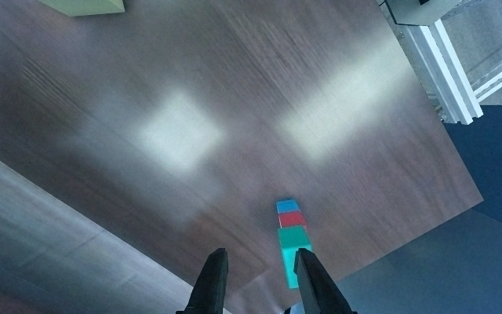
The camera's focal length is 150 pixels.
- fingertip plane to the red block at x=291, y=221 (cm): 6.7
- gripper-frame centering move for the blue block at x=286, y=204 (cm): right by 4.4, down by 2.5
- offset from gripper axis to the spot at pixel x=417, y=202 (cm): right by 24.4, down by 2.8
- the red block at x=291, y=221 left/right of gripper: right
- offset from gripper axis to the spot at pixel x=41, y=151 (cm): left by 29.5, up by 5.1
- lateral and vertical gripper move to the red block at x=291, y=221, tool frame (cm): right by 4.1, down by 2.4
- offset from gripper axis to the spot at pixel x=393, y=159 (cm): right by 18.8, up by 4.1
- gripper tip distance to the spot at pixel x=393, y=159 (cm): 22.3
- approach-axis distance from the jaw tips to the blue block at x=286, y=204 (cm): 10.4
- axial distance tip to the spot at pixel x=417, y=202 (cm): 11.4
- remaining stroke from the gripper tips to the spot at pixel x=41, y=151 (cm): 11.6
